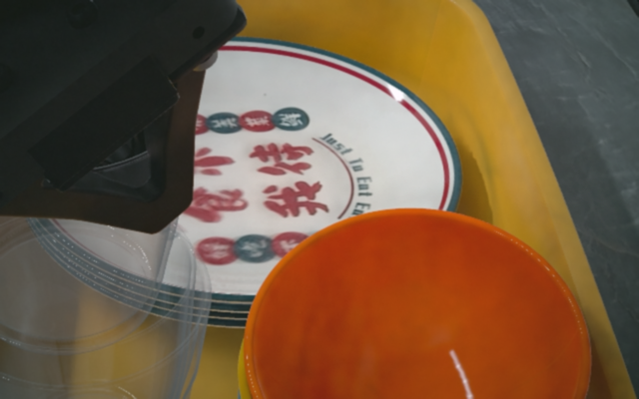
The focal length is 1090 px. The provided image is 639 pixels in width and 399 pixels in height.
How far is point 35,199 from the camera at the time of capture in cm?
23.4

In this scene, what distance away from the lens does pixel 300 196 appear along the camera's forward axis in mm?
497

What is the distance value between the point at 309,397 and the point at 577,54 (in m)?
0.371

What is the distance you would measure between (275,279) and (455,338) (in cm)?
7.6

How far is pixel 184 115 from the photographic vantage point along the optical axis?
10.04 inches

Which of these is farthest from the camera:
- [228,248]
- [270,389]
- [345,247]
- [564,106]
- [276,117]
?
[564,106]

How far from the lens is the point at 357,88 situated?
0.552 m

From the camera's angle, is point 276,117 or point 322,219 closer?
point 322,219

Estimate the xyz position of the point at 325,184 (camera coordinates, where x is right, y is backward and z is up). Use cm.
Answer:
(0.3, -50.6, 0.7)

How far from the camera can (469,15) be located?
55.5 centimetres

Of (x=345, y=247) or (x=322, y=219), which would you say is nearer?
(x=345, y=247)

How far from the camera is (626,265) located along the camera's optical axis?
0.525 m

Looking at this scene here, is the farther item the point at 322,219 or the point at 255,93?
the point at 255,93

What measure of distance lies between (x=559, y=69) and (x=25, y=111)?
0.522m

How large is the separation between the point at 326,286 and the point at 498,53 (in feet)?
0.601

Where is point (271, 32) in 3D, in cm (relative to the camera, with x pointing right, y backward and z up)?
(-2.6, -59.0, 9.0)

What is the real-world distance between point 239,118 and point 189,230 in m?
0.091

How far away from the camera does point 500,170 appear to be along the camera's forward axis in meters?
0.492

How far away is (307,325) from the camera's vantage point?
1.295ft

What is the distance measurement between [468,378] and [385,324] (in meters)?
0.036

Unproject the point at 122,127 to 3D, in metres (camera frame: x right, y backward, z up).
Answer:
(-0.035, -0.195, 0.013)

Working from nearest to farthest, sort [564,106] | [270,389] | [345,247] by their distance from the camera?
1. [270,389]
2. [345,247]
3. [564,106]

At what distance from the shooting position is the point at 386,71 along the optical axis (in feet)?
1.983
